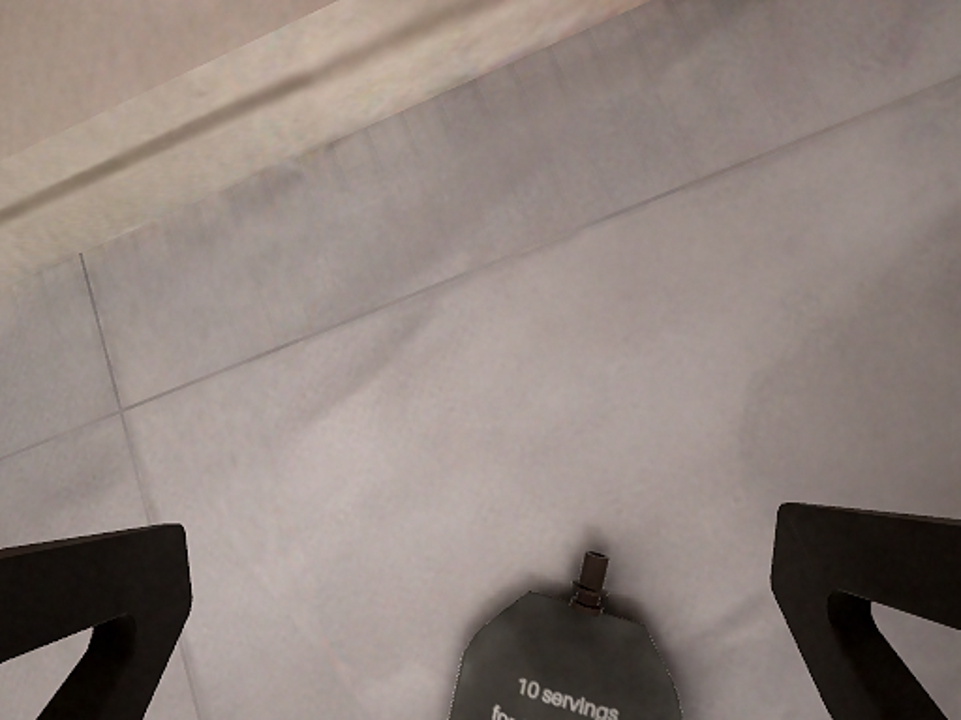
### Aligning with the surface at (513,602). Lateral correction? Vertical correction?
About 0.014 m right and 0.113 m down.

### How far the fingers are from the surface at (672,692)?
0.210 m in a straight line.

### is the surface at (610,696) more right than the gripper fingers
Answer yes or no.
Yes.

### how far ahead along the gripper direction is the surface at (610,696)
About 0.134 m.

### Would a 0.4 m advance of the TCP along its approach vector fall short of the surface at (513,602)? Answer yes or no.
No.

### How far above or below the gripper's pointing line is the surface at (610,696) in the wrist camera image?
Jog 0.141 m down.

